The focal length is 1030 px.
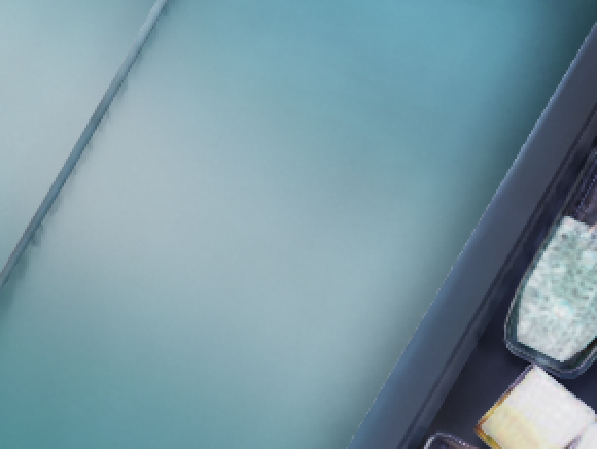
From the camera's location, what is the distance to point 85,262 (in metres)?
0.25

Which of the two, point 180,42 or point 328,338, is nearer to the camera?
point 328,338

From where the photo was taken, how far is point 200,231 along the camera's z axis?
24.5cm

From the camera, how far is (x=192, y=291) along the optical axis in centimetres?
24.0

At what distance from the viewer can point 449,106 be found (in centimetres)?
23.8

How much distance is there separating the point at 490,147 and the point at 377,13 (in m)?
0.05

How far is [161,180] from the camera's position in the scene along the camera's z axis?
0.830 feet

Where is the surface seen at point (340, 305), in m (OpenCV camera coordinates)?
(0.009, 0.018, 0.228)

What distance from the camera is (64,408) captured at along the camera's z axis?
0.782ft

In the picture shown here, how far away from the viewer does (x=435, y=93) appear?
24.0 centimetres

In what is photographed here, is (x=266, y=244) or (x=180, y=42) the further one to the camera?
(x=180, y=42)

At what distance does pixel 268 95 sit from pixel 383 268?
0.06m

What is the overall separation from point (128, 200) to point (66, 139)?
0.089 ft

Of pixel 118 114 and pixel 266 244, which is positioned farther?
pixel 118 114

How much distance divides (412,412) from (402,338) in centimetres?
2.6

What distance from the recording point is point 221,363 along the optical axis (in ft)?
0.76

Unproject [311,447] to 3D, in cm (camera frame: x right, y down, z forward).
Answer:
(0.3, 4.8, 21.8)
